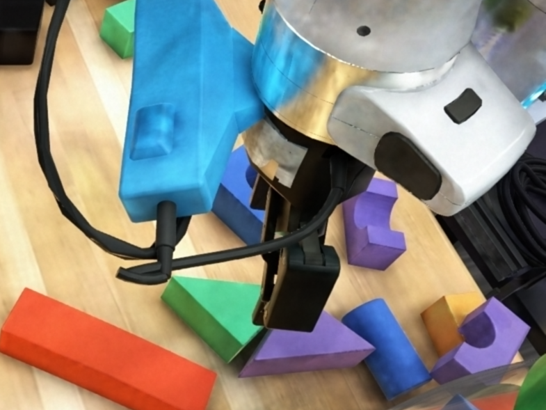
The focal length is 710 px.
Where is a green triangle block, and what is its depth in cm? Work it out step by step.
Pixel: (229, 310)
Opposite edges: (197, 277), (255, 335)
Size in the image = √((255 - 197)² + (335 - 277)²) = 82 px
Physical size ≈ 6.2 cm
Distance = focal length × physical size / size in the image = 710 × 6.2 / 82 = 53.7 cm
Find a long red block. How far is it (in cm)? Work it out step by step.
Pixel: (136, 386)
Opposite edges: (7, 317), (206, 405)
Size in the image = √((206 - 7)² + (405 - 317)²) = 218 px
Physical size ≈ 14.9 cm
Distance = focal length × physical size / size in the image = 710 × 14.9 / 218 = 48.5 cm
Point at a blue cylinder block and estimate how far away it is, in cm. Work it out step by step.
Pixel: (390, 367)
Opposite edges: (360, 305), (411, 391)
Size in the image = √((411 - 360)² + (391 - 305)²) = 100 px
Physical size ≈ 7.6 cm
Distance = focal length × physical size / size in the image = 710 × 7.6 / 100 = 54.0 cm
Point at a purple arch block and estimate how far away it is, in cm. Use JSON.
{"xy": [364, 234], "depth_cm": 62.1}
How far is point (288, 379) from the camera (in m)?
0.561
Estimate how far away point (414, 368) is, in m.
0.553
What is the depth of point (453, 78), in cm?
30.4
